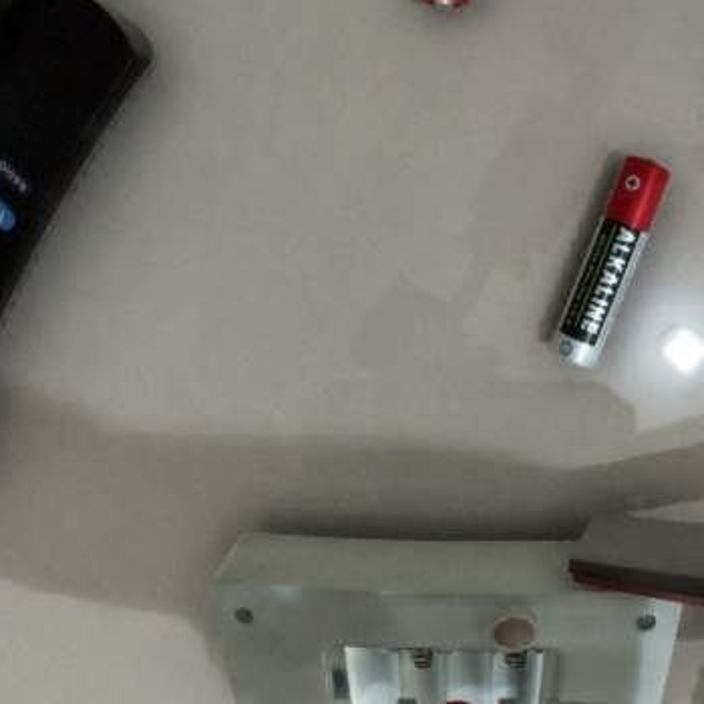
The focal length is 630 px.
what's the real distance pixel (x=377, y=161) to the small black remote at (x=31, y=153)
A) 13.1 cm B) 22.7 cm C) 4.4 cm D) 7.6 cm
D
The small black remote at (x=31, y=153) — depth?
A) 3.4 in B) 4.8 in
B
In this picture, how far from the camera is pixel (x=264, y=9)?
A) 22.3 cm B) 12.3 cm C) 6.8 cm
B
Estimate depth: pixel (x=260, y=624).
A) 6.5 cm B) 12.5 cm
B
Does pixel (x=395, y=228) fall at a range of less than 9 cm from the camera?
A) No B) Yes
A
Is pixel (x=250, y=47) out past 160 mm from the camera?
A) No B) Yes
A
